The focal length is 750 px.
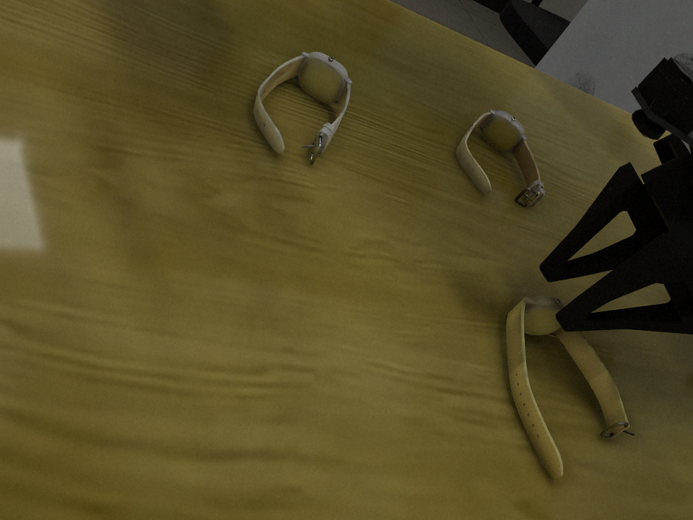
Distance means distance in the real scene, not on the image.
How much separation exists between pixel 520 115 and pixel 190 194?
43.9cm

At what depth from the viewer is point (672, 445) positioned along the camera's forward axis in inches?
18.05

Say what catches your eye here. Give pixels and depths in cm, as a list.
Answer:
- beige watch [542, 320]: 44.5 cm
- white watch [513, 140]: 62.0 cm

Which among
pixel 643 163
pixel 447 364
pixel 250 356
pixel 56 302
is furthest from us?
pixel 643 163

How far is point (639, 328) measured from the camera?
16.10 inches

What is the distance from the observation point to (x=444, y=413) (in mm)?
367

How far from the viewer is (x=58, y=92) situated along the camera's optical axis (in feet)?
1.252

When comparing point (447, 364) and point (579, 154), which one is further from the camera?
point (579, 154)

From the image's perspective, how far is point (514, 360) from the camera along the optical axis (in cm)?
41.3

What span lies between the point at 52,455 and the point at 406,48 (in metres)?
0.528

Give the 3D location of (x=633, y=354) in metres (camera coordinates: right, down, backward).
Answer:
(0.200, 0.066, -0.513)

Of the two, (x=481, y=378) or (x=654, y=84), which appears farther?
(x=481, y=378)

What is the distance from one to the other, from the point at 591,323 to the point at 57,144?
0.292m

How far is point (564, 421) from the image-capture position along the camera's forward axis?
41.5 cm

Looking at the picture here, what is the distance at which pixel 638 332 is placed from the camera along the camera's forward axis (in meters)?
0.540

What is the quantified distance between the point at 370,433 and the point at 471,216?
235mm

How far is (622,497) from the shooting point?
39.5 cm

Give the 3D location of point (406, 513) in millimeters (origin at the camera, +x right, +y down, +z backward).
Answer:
(25, 107, -311)
